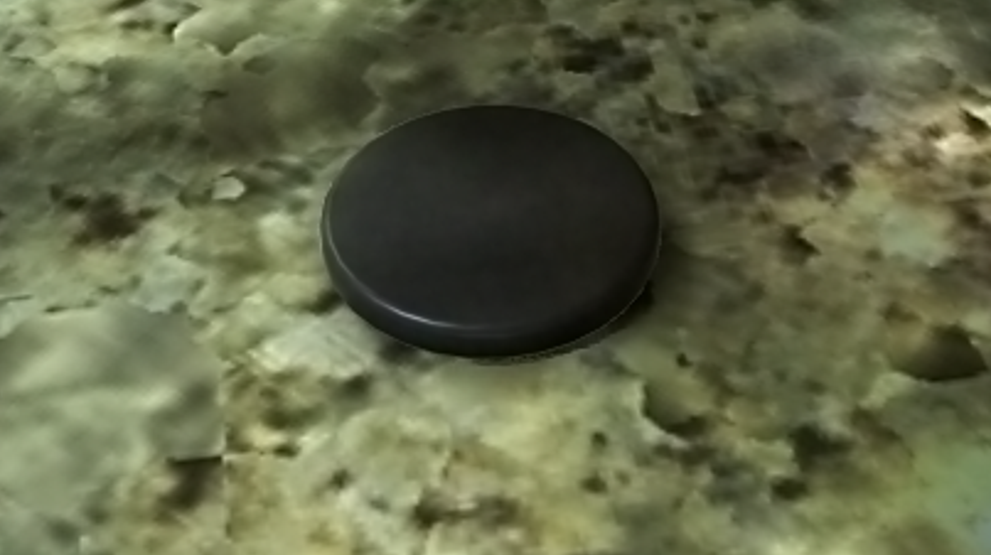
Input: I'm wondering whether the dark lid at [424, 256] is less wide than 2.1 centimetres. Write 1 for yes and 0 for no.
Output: 0
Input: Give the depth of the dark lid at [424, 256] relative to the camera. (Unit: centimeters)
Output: 28.4 centimetres
